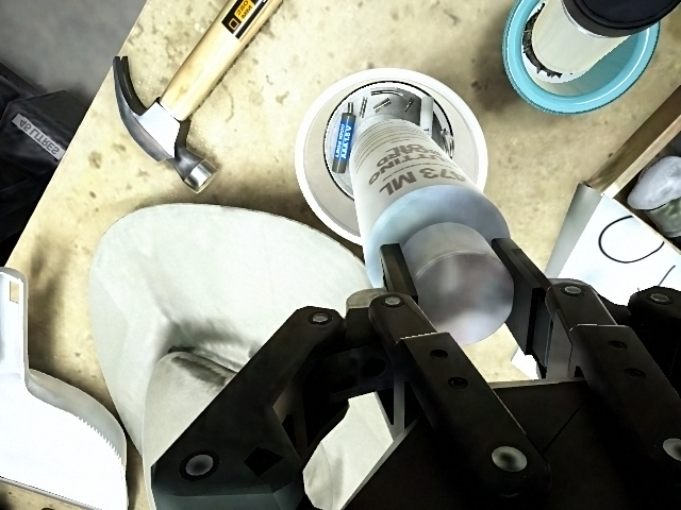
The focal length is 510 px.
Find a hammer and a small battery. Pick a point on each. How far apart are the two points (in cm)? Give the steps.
Hammer: at (165, 119), depth ~ 37.3 cm
Small battery: at (344, 147), depth ~ 37.3 cm
Offset across the image ~ 13.1 cm
Depth offset = 37.3 - 37.3 = 0.0 cm
Total distance = sqrt(offset across the image**2 + depth offset**2) = sqrt(13.1**2 + 0.0**2) = 13.1 cm
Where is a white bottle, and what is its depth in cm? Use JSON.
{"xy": [404, 196], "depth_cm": 17.2}
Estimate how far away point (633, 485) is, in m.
0.077
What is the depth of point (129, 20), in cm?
124.6
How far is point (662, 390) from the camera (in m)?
0.086
